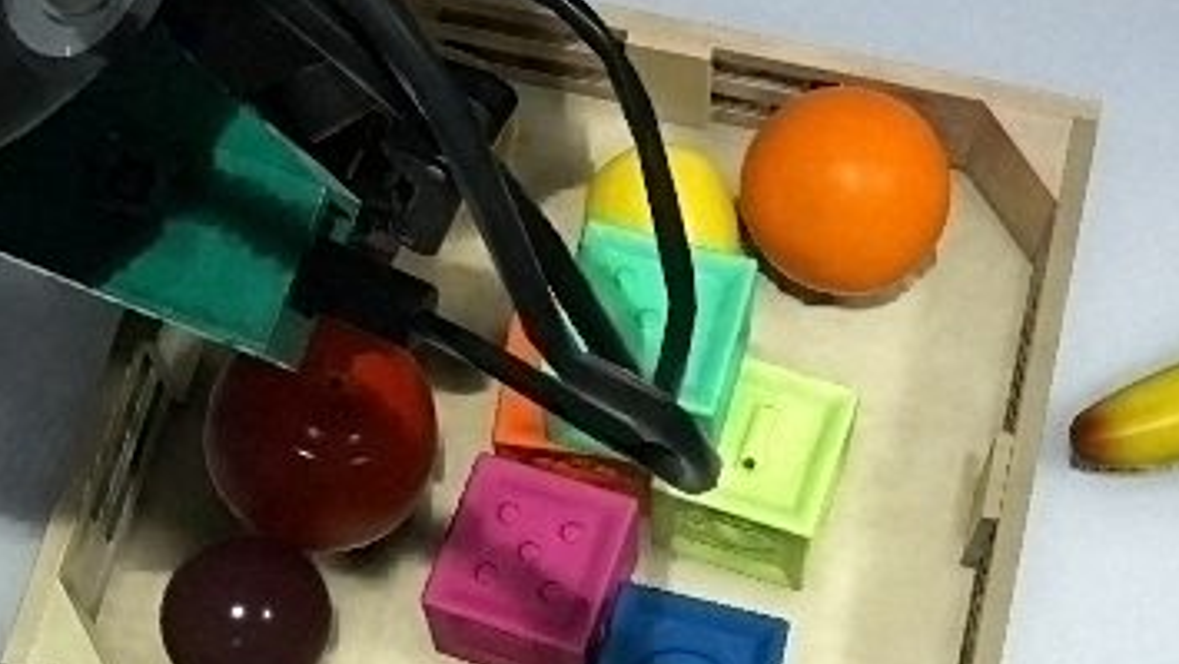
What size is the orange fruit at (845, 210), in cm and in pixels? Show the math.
True size ~ 6.9 cm
Opposite edges: (845, 86), (845, 295)
Size in the image = 295 - 86 = 209 px
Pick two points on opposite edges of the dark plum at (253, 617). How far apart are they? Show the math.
True size ~ 5.4 cm
Opposite edges: (160, 617), (332, 617)
Size in the image = 332 - 160 = 172 px
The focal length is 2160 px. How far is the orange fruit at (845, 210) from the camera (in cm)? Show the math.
Distance from the camera = focal length * true size / size in the image = 2160 * 6.9 / 209 = 71.3 cm
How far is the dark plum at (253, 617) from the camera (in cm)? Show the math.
Distance from the camera = focal length * true size / size in the image = 2160 * 5.4 / 172 = 67.8 cm
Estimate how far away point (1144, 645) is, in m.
0.715
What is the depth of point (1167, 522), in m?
0.730
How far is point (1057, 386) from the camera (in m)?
0.749
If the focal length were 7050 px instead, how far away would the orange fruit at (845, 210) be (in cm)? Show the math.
Distance from the camera = focal length * true size / size in the image = 7050 * 6.9 / 209 = 232.8 cm
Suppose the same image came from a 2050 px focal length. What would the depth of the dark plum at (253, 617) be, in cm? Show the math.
Distance from the camera = focal length * true size / size in the image = 2050 * 5.4 / 172 = 64.4 cm
